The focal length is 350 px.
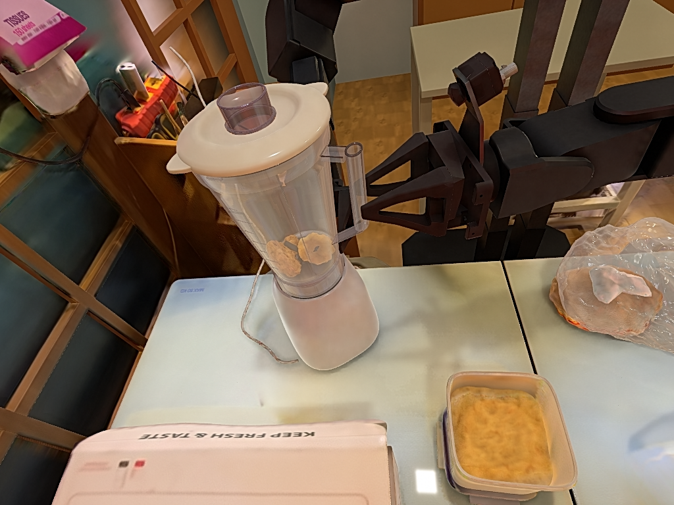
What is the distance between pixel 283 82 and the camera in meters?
0.639

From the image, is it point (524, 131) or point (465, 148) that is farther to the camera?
point (524, 131)

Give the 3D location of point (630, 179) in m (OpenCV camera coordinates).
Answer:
(0.275, -0.069, 0.333)

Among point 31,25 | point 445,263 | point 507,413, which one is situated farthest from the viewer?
point 445,263

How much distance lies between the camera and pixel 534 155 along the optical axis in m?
0.293

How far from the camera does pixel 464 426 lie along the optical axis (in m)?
0.392

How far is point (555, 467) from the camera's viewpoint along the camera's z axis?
1.176 ft

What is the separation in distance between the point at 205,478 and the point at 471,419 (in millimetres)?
285

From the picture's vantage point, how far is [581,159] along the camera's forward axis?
29.4cm

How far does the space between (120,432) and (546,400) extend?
478 millimetres

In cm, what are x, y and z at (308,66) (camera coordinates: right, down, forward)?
(-4.7, -30.6, 58.1)

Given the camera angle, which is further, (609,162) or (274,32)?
(274,32)

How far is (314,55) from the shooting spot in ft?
1.942

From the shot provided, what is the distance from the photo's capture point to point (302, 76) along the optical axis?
57.7 centimetres

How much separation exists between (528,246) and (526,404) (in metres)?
0.703

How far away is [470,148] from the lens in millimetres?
303

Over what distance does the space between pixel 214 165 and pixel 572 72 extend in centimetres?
70.4
